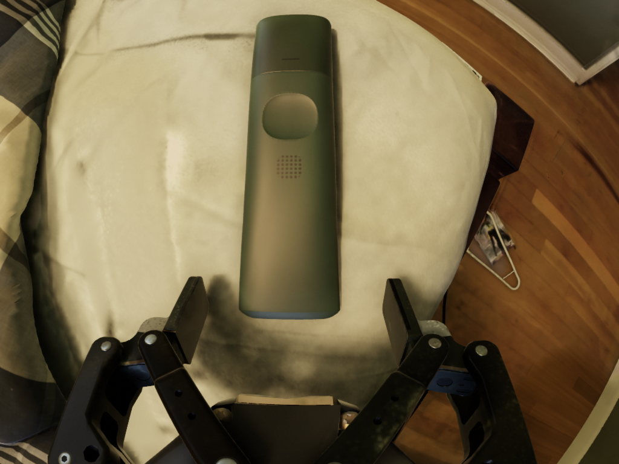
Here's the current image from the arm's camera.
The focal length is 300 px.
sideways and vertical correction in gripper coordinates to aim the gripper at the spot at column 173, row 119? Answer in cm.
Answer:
7.9 centimetres to the left, 7.5 centimetres up
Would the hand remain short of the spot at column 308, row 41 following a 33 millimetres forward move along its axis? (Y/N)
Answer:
Y
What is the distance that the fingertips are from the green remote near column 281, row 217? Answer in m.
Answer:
0.032 metres
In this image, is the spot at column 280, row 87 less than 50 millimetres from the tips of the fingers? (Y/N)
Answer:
N
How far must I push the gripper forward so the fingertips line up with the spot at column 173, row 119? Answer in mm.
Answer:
59 millimetres
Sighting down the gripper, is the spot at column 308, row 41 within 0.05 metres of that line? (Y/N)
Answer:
N
